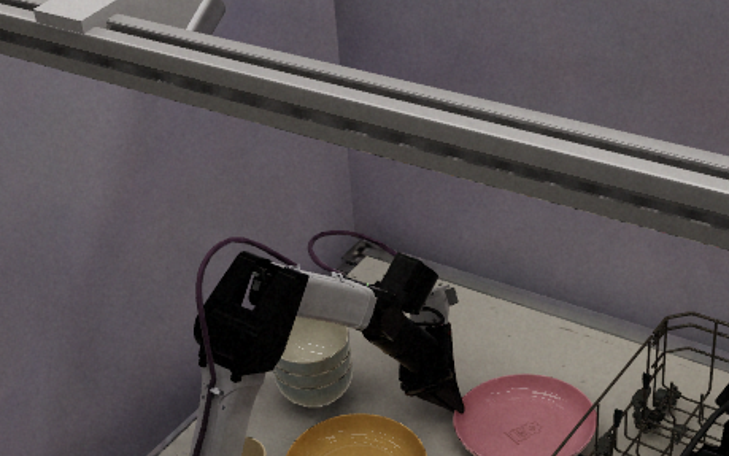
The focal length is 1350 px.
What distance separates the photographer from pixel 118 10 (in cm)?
78.8

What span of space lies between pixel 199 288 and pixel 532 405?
25.44 inches

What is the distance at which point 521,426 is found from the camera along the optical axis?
1.91 m

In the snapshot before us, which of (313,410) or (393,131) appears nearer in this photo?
(393,131)

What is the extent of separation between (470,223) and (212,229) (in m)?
0.44

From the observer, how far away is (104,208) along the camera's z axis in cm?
176.4

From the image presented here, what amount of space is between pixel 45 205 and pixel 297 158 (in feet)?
1.80

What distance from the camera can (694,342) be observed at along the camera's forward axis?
6.720 feet

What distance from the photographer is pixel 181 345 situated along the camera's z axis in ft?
6.54

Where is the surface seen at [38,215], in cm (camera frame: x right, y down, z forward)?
(-40.3, -1.6, 166.3)

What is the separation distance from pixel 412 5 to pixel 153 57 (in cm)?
130.7

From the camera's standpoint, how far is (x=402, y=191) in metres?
2.23

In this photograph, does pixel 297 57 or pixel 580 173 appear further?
pixel 297 57

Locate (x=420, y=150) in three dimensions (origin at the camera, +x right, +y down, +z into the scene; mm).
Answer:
(27, -38, 672)

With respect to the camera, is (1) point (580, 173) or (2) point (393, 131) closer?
(1) point (580, 173)

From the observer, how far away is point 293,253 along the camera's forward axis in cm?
218.6

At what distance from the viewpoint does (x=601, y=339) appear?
2.06m

